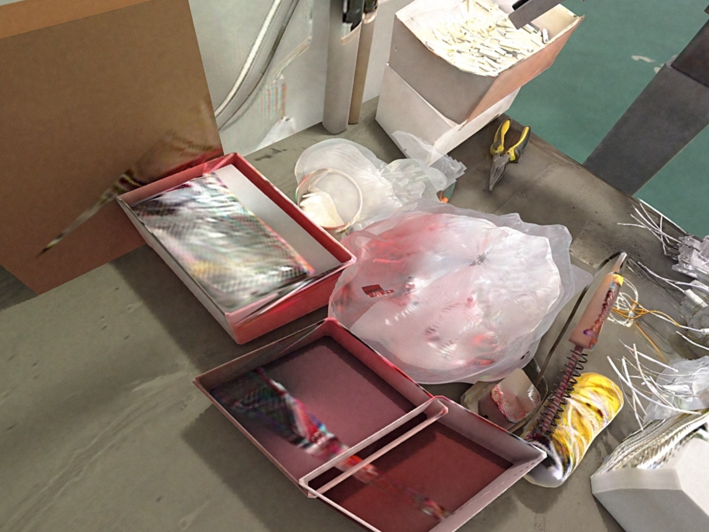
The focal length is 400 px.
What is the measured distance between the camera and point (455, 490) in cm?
41.6

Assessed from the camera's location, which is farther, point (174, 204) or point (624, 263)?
point (174, 204)

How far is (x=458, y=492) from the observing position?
41.5cm

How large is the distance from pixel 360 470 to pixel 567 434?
23.1cm

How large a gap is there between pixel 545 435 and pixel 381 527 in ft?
0.641

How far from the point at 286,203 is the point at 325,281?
0.121 m

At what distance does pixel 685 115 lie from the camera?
33.12 inches

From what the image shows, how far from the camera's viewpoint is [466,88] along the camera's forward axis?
1.842 ft

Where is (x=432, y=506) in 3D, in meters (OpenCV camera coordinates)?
(0.076, 0.242, 0.405)

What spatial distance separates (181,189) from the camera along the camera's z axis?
519 mm

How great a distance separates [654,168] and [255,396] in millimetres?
1000

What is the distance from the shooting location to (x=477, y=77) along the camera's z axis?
0.541 meters

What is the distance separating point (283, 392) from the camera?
44.5 cm

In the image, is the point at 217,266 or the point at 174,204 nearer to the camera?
the point at 217,266

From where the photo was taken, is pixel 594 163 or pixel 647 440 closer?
pixel 647 440

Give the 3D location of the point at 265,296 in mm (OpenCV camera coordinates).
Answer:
(-103, 35, 453)

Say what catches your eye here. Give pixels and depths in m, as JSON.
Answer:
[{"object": "soldering iron", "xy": [586, 330], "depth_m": 0.446}]

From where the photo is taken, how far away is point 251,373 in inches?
17.73
